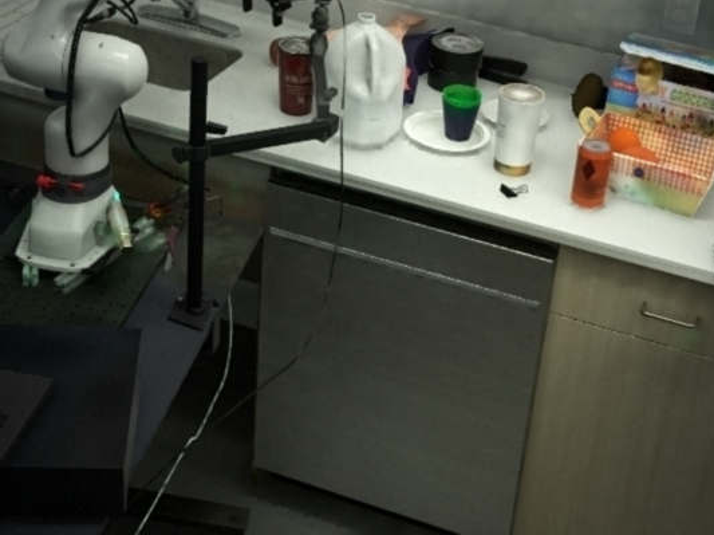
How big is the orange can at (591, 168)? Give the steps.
Physical span ≈ 13.0 cm
Endpoints: (585, 207), (597, 139)
Span in the image = √((597 - 585)² + (207 - 139)²) = 69 px
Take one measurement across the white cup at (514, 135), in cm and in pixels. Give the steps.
Physical span ≈ 8.0 cm
Endpoints: (495, 134), (537, 138)
Span in the image = √((537 - 495)² + (138 - 134)²) = 42 px
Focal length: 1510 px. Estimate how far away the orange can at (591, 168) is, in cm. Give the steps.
Distance from the camera = focal length · physical span / span in the image = 1510 · 13.0 / 69 = 284.5 cm
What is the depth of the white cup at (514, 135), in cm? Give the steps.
Distance from the camera = focal length · physical span / span in the image = 1510 · 8.0 / 42 = 287.6 cm
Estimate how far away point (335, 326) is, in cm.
305.6
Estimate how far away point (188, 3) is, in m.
3.39
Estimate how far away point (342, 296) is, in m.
3.02
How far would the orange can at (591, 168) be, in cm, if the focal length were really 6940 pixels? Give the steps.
Distance from the camera = focal length · physical span / span in the image = 6940 · 13.0 / 69 = 1307.5 cm
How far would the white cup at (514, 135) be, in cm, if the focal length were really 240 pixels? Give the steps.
Distance from the camera = focal length · physical span / span in the image = 240 · 8.0 / 42 = 45.7 cm
